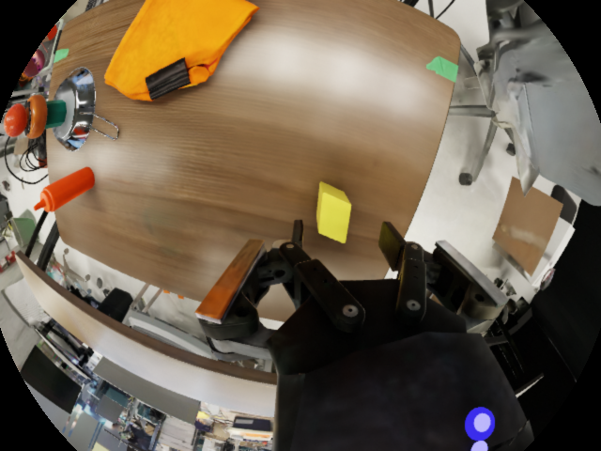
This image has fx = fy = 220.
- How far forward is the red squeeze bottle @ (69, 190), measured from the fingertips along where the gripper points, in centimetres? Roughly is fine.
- Roughly 1 cm ahead of the tips.
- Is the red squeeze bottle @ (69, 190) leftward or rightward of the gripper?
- Left, no doubt.
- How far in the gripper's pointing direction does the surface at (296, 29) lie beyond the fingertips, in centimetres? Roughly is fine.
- 7 cm along the approach axis.
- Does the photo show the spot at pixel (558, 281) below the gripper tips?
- Yes.
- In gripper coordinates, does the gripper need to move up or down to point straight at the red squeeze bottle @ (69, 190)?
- In the gripper's frame, pointing straight at the red squeeze bottle @ (69, 190) requires the gripper to move up.
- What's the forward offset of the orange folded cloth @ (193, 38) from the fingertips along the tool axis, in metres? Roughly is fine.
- 0.05 m along the approach axis.
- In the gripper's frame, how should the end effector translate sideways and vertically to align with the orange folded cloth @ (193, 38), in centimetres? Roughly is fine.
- The gripper should go 14 cm to the left and 18 cm up.
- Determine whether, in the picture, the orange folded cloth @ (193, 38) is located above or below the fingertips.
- The orange folded cloth @ (193, 38) appears above the fingertips in the picture.
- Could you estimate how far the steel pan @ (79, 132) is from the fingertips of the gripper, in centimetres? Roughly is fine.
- Roughly 37 cm.
